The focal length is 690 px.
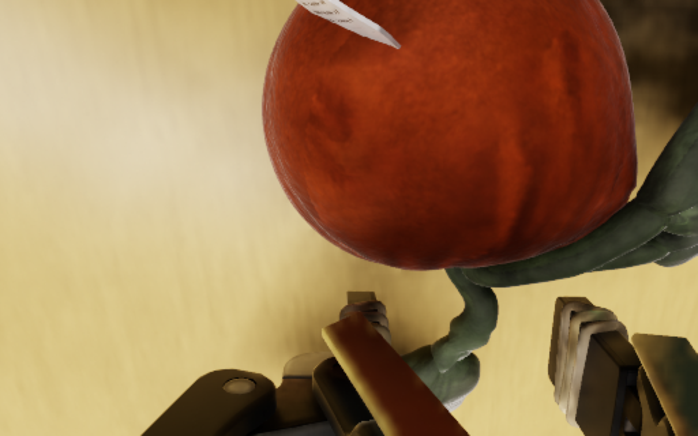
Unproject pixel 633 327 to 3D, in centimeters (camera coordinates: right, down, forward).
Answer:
(9.7, 3.7, 23.6)

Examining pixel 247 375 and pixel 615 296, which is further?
pixel 615 296

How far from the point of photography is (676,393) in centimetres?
10.0

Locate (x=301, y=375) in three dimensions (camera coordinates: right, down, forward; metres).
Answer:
(-0.009, 0.029, 0.129)

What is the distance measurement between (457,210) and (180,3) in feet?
0.325

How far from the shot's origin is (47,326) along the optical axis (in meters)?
0.227

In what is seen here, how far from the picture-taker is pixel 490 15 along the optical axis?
0.368ft

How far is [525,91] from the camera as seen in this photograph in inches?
4.42

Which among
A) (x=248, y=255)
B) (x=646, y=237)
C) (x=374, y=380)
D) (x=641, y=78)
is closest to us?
(x=374, y=380)

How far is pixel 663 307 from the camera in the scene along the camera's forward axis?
0.232 m

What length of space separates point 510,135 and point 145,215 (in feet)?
0.423

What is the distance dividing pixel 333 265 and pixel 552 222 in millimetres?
104

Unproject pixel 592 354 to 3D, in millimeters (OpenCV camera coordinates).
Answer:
(50, 28, 143)

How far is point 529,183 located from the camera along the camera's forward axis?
4.59 inches

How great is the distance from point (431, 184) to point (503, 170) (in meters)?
0.012

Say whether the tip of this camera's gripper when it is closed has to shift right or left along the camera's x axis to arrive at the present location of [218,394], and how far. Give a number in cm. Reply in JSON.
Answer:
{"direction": "left", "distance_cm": 4.7}

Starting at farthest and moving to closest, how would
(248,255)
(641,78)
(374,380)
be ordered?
1. (248,255)
2. (641,78)
3. (374,380)

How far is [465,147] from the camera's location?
0.112m

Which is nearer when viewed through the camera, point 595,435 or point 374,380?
point 374,380

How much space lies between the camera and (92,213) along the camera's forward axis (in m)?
0.206

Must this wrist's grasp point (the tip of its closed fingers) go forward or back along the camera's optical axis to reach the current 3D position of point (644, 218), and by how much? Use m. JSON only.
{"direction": "back", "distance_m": 0.039}

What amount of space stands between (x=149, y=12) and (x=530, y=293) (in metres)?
0.144

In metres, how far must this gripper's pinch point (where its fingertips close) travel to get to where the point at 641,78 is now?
0.087

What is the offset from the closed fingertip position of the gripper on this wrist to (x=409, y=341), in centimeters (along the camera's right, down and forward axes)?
(-0.6, 1.5, 6.6)

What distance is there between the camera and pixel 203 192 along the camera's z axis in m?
0.204

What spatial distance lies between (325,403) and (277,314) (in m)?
0.117

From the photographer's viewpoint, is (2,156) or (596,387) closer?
(596,387)
